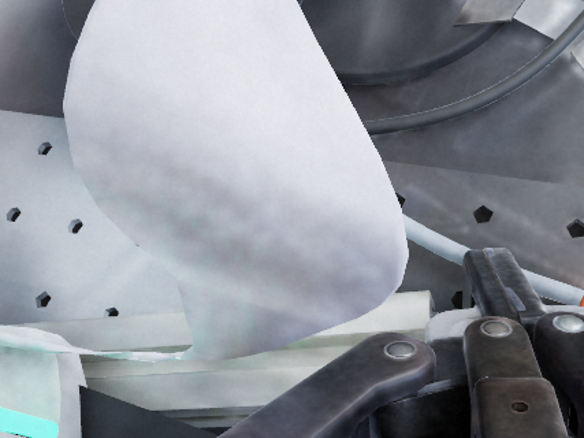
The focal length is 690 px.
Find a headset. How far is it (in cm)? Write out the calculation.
Position in the image: (241, 69)
Opposite edges: (70, 66), (405, 241)
Size in the image = √((405 − 70)² + (241 − 66)²) = 378 px
Actual size ≈ 2.9 cm
Depth = focal length × actual size / size in the image = 690 × 2.9 / 378 = 5.3 cm
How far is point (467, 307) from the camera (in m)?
0.163
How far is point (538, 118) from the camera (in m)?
0.213
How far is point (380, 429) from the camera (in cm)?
11.8
